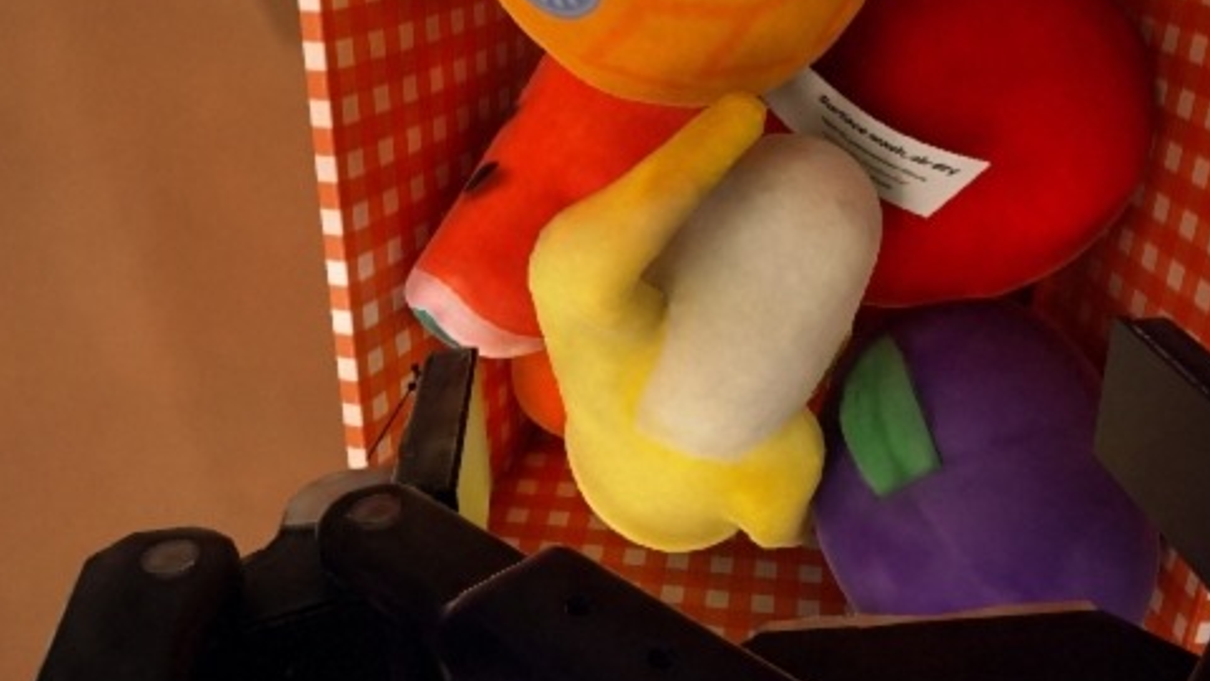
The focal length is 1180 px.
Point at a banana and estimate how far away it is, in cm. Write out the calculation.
Pixel: (712, 366)
Edge pixels: (529, 279), (841, 354)
Apparent size = √((841 − 529)² + (354 − 279)²) = 321 px
True size ≈ 6.0 cm
Depth = focal length × true size ÷ apparent size = 1180 × 6.0 ÷ 321 = 22.1 cm
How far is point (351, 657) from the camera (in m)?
0.112
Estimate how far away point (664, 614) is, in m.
0.091
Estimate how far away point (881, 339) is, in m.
0.245
